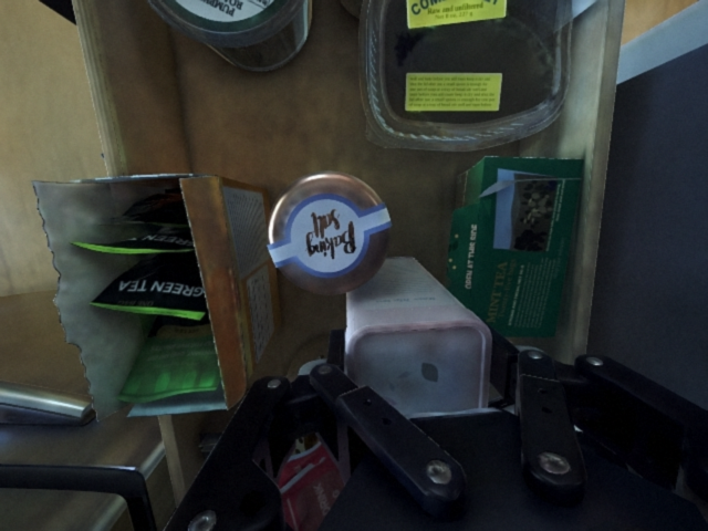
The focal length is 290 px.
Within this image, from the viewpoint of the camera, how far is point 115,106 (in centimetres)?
18.8

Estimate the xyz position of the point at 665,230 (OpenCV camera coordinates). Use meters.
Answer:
(0.194, -0.022, 0.183)

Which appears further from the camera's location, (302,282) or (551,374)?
(302,282)

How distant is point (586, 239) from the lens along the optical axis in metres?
0.203

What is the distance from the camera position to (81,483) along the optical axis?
24.8 cm

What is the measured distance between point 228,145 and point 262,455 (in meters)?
0.264

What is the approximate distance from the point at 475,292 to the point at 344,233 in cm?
11.4

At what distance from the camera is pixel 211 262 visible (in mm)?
160

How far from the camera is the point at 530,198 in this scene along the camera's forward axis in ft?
0.651

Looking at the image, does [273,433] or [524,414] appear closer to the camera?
[524,414]

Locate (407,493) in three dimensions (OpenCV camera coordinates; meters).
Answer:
(0.012, 0.051, 0.066)

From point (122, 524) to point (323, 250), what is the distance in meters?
0.270

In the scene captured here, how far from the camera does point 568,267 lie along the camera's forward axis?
0.219 metres

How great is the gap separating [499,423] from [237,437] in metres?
0.075

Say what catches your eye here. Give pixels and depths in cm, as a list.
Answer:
- green box (522, 229): 20.1 cm
- small can (330, 235): 14.7 cm
- tea sachet (180, 240): 17.2 cm

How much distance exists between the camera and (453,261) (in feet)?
0.670

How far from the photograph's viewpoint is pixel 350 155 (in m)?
0.273

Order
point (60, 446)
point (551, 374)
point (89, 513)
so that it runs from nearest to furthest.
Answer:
point (551, 374) → point (89, 513) → point (60, 446)
